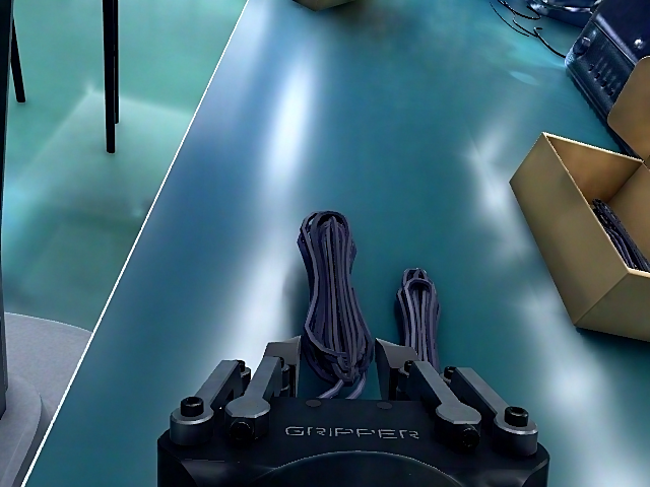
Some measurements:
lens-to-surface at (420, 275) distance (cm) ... 30.8
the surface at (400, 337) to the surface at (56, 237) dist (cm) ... 114.5
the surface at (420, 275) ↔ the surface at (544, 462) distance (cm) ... 20.1
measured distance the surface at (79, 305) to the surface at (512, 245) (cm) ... 98.4
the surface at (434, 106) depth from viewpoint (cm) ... 52.6
